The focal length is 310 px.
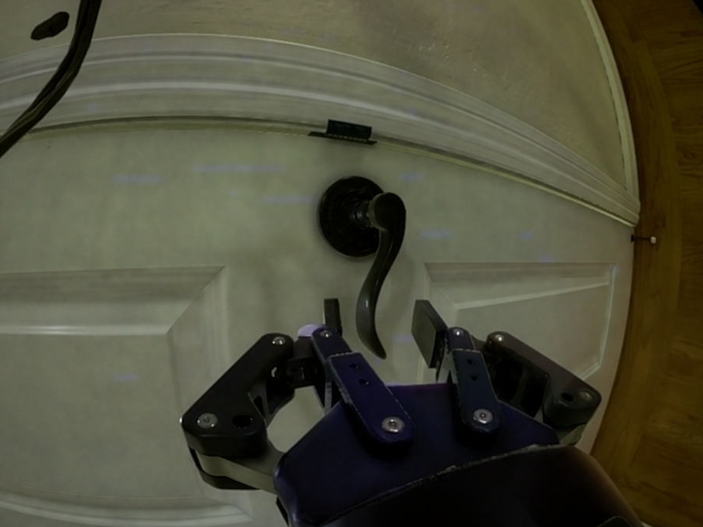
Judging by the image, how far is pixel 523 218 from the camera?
349 millimetres

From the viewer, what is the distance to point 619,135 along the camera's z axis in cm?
55.3

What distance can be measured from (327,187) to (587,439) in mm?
990

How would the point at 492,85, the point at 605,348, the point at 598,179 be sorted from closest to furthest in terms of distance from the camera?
the point at 492,85 → the point at 598,179 → the point at 605,348

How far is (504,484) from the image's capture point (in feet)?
0.11

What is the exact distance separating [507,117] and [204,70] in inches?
12.36

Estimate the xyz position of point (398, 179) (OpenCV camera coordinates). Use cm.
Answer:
(4.1, -7.4, 26.4)

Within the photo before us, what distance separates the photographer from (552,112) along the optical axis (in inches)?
14.87

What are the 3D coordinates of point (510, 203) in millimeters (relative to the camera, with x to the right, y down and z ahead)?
(191, -73, 335)

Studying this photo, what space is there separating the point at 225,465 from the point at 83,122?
241mm

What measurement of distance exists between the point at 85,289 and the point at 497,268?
1.320 ft

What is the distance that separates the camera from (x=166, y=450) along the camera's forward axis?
0.19 metres

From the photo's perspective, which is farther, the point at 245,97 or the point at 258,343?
the point at 245,97

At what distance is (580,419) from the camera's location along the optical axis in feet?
0.25

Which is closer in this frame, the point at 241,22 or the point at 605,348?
the point at 241,22

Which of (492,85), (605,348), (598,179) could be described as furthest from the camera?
(605,348)

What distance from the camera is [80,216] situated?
6.19 inches

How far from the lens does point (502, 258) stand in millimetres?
333

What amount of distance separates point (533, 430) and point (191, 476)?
0.27m

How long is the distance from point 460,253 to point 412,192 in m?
0.08

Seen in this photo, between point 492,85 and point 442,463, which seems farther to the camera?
point 492,85

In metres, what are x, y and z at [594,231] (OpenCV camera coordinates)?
(0.469, -0.065, 0.469)

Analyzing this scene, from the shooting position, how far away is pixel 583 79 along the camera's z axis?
17.81 inches
